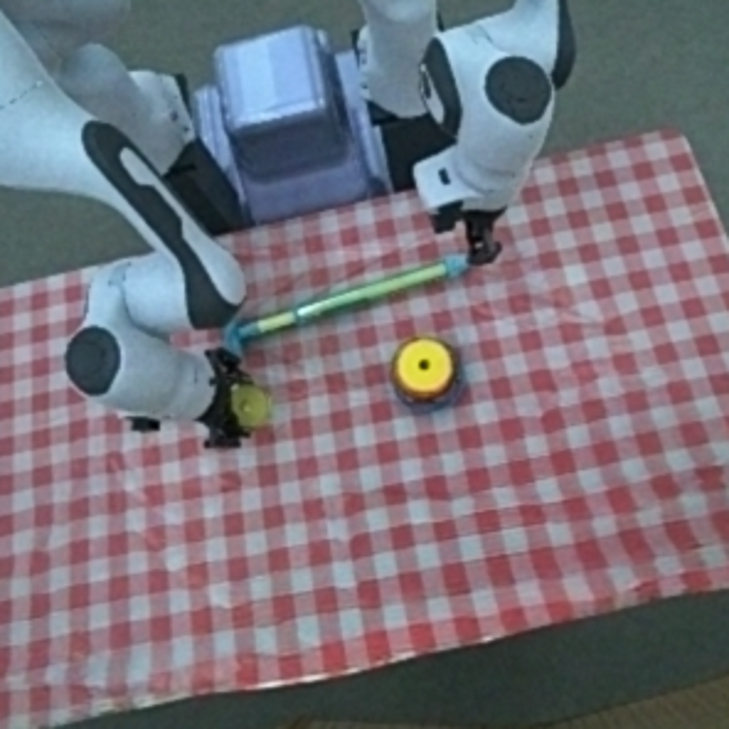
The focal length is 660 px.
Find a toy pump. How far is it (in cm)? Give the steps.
Pixel: (232, 341)
Edge pixels: (227, 341), (452, 256)
Apparent size = √((452 - 227)² + (341 - 256)²) = 241 px
Physical size ≈ 39.3 cm
Distance = focal length × physical size / apparent size = 660 × 39.3 / 241 = 107.6 cm
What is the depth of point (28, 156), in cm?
59.7
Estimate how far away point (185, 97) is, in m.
1.25
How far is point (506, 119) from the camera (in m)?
0.65
